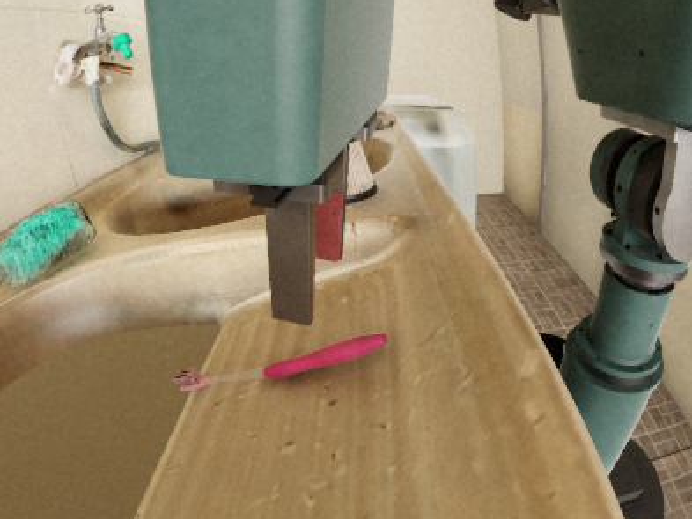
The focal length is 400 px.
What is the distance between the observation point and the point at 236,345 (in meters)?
0.318

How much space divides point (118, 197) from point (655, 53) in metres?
0.778

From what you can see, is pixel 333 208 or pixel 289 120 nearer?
pixel 289 120

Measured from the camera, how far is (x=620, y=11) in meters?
0.250

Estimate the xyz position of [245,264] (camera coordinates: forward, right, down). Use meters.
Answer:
(0.370, -0.096, 0.005)

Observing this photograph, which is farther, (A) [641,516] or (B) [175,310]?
(A) [641,516]

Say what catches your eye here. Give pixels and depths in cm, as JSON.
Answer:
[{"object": "grey hose", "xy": [125, 146], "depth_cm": 66.4}, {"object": "pink toothbrush", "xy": [354, 349], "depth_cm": 22.3}, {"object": "green scrub brush", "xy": [20, 264], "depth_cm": 32.4}]

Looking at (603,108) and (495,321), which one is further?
(603,108)

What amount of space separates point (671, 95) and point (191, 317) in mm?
495

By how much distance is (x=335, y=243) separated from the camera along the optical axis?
0.681 ft

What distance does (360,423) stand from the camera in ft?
0.647

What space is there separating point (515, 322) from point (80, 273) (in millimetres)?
406

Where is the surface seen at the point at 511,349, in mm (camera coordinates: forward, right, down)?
(167, 76, 40)

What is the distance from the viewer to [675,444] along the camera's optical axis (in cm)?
89.4

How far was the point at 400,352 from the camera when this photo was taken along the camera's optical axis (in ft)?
0.738

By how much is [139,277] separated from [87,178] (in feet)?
1.139

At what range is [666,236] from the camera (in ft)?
0.986

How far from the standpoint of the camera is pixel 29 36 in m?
0.401
